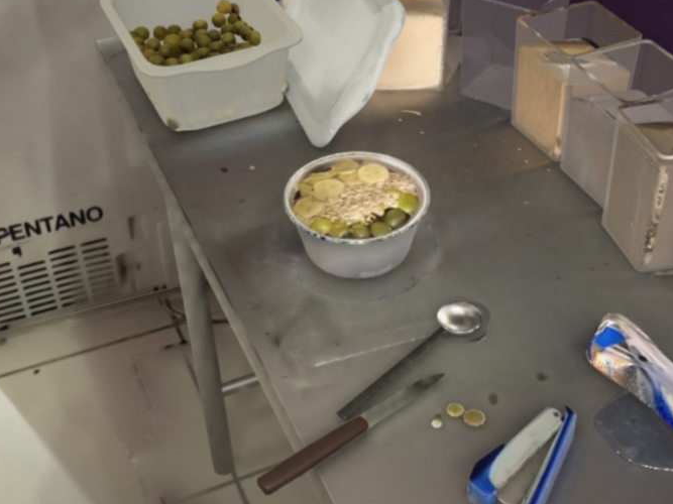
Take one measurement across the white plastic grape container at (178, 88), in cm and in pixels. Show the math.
True size: about 18.3 cm
Edges: (137, 76), (279, 4)
Size in the image = sqrt((279 - 137)^2 + (76 - 4)^2) = 159 px
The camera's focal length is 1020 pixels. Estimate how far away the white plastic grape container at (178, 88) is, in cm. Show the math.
Distance from the camera = focal length * true size / size in the image = 1020 * 18.3 / 159 = 117.4 cm
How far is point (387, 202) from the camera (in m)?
0.940
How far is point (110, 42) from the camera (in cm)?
131.6
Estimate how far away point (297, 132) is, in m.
1.147
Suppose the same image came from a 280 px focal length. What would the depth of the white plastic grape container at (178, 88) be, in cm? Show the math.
Distance from the camera = focal length * true size / size in the image = 280 * 18.3 / 159 = 32.2 cm
